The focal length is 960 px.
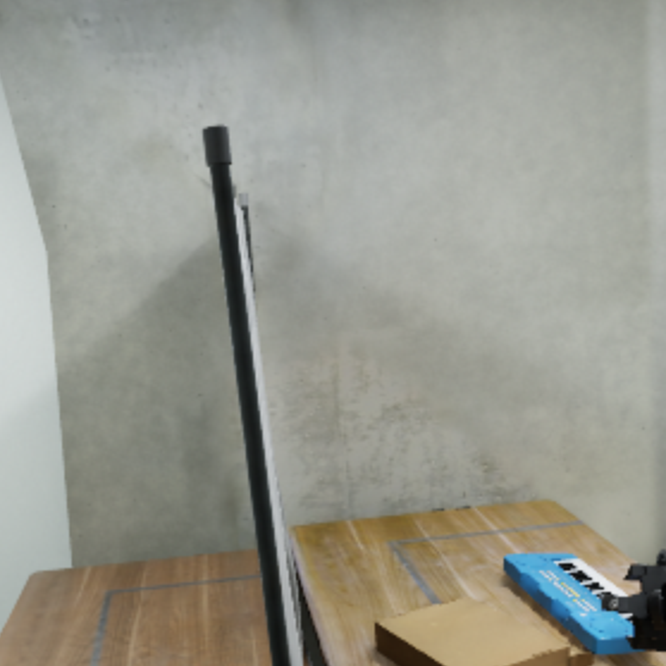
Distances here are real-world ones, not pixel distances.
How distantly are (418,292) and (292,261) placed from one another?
1.132 feet

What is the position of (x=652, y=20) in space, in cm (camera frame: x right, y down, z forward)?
(78.8, -77.3, 262.5)

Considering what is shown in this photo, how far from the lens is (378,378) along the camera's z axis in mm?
2620

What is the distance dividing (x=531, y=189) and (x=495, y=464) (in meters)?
0.731

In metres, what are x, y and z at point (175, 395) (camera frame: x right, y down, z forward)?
(-0.424, 0.168, 2.552)

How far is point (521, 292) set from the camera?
8.695ft

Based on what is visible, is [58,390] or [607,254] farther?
[607,254]

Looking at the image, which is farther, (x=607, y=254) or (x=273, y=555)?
(x=607, y=254)

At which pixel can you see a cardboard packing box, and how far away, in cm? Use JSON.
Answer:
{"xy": [466, 636], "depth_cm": 171.1}

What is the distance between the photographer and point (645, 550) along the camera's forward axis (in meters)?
2.761

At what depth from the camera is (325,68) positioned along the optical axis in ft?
8.292

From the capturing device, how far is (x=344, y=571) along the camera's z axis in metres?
2.234

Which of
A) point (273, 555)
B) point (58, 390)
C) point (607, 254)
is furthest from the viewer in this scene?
point (607, 254)

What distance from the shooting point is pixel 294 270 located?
2.566 metres

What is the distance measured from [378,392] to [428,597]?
2.314 feet

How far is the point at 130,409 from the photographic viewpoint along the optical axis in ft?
8.332

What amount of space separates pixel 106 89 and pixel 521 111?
106.0cm

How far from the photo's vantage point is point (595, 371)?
2.696 metres
